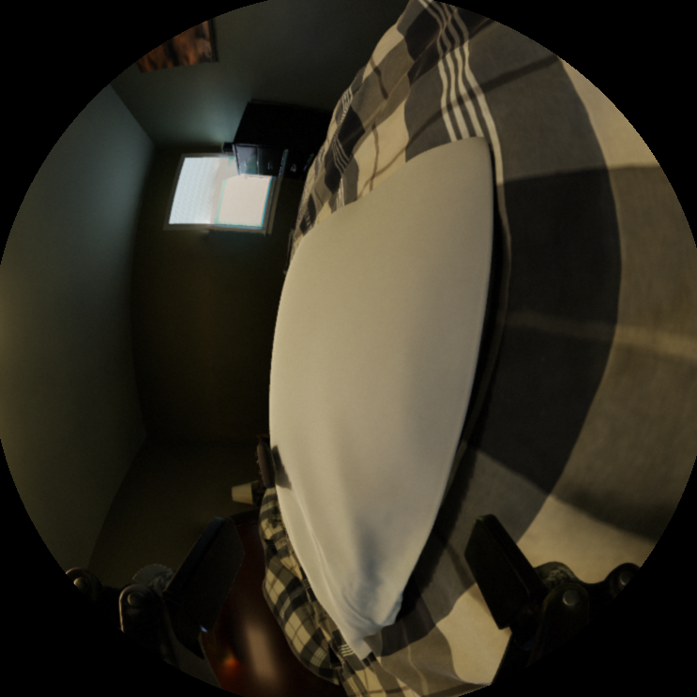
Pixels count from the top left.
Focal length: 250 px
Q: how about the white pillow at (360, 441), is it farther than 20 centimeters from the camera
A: Nope.
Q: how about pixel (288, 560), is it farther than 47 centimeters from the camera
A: Yep.
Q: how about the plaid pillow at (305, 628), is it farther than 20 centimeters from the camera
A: Yep.
